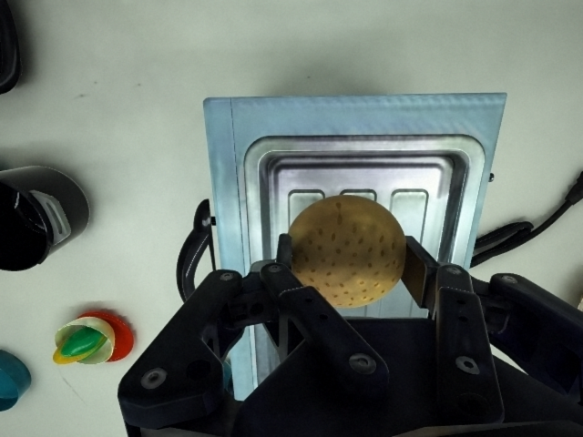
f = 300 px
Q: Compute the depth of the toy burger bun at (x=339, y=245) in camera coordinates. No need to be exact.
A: 15 cm.
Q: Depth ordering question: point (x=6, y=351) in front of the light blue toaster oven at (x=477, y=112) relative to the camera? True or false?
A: False.
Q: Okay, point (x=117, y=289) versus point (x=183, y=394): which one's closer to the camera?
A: Point (x=183, y=394).
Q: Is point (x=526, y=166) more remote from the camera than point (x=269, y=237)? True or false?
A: True.
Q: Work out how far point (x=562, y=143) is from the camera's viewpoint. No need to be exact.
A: 39 cm.
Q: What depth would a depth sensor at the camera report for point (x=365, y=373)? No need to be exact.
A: 7 cm.
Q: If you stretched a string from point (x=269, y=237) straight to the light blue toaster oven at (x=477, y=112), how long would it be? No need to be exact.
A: 15 cm.
